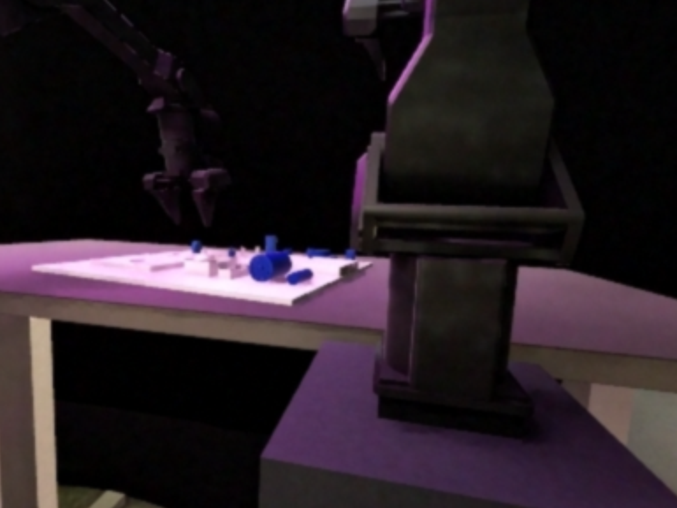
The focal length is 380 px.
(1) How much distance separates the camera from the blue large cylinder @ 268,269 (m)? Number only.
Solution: 0.442
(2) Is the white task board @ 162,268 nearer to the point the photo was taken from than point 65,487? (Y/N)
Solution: Y
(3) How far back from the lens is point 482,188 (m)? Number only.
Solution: 0.177
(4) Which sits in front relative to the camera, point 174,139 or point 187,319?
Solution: point 187,319
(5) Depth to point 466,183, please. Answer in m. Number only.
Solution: 0.177
